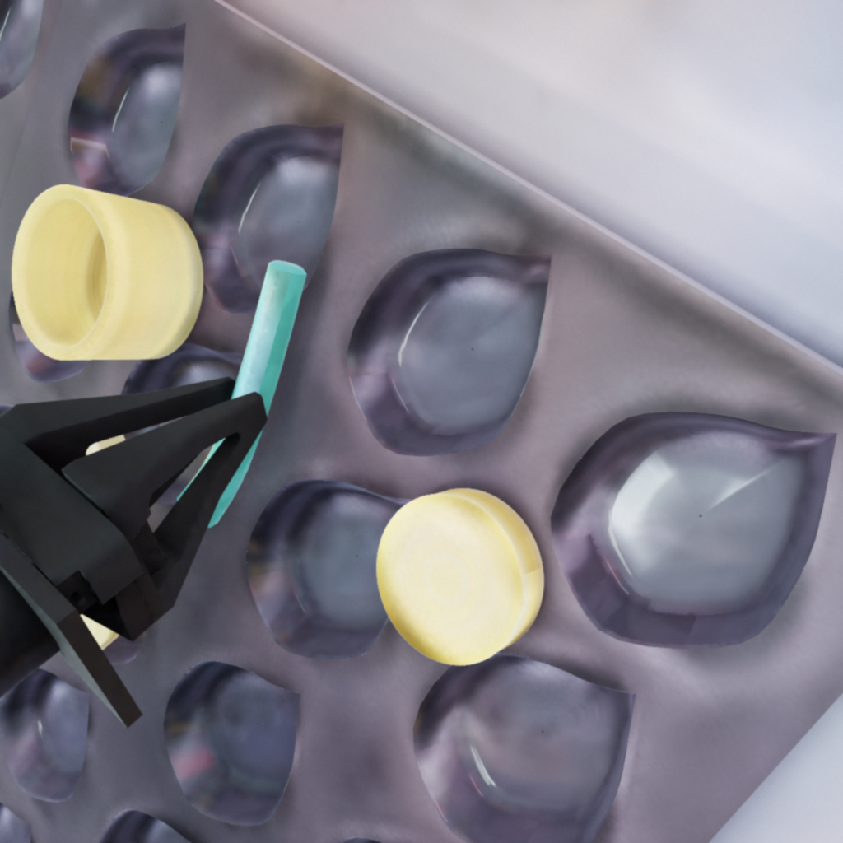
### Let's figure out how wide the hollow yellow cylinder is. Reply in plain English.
Measured across, the hollow yellow cylinder comes to 7.9 centimeters.

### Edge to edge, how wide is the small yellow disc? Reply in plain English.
A grasp on the small yellow disc requires a jaw opening of about 5.8 centimeters.

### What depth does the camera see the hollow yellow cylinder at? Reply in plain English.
The depth of the hollow yellow cylinder is 36.8 centimeters.

